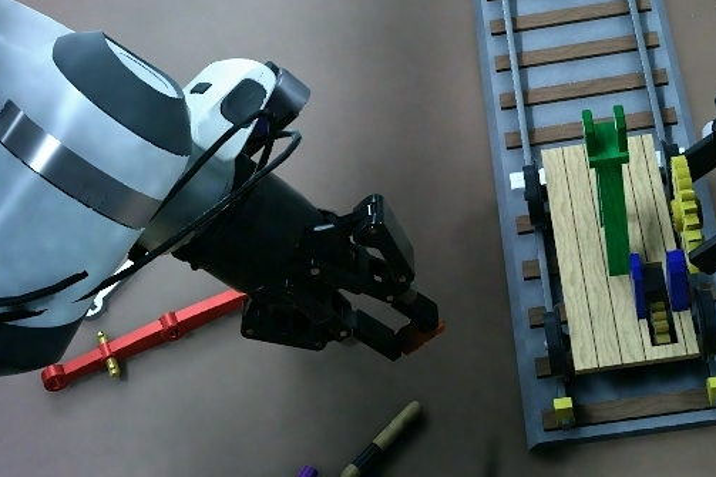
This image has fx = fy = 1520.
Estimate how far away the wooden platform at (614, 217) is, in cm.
102.6
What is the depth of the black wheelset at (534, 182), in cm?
115.2
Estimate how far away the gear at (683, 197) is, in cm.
95.8
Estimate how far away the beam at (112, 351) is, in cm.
113.4
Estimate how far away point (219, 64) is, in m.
0.941
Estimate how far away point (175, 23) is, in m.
1.397
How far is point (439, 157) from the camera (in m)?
1.244
